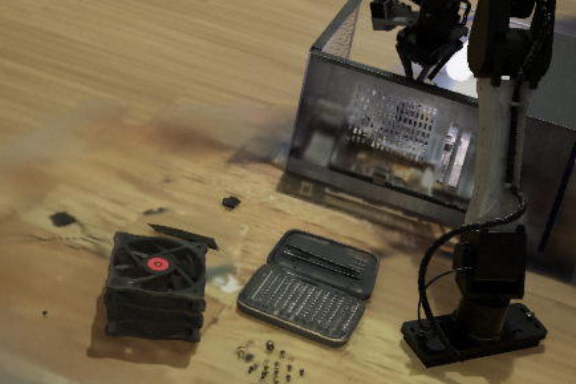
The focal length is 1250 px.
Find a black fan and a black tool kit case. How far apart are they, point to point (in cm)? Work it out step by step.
Black fan: at (178, 263), depth: about 161.3 cm
Black tool kit case: at (289, 279), depth: about 170.4 cm
Gap across the image: about 14.6 cm
Depth gap = 170.4 - 161.3 = 9.1 cm
Straight-line distance = sqrt(gap across the image^2 + depth gap^2) = sqrt(14.6^2 + 9.1^2) = 17.2 cm
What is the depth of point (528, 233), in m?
1.891
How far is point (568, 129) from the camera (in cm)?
178.5
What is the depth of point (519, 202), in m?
1.562
